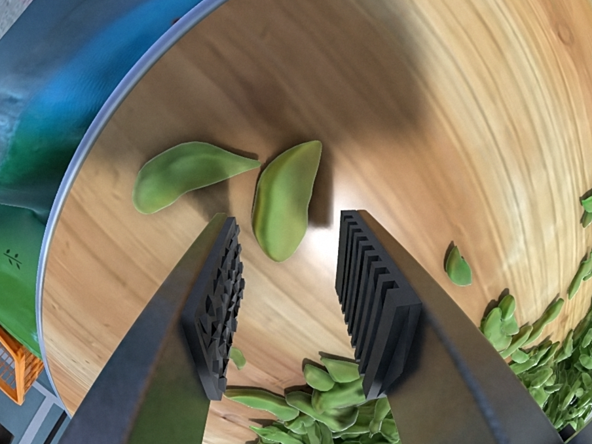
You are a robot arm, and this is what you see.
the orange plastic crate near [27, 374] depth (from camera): 32.4cm
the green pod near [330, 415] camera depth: 11.7cm
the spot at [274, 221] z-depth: 8.2cm
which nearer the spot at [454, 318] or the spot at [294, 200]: The spot at [454, 318]
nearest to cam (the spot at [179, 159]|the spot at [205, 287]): The spot at [205, 287]
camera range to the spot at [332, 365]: 11.4cm
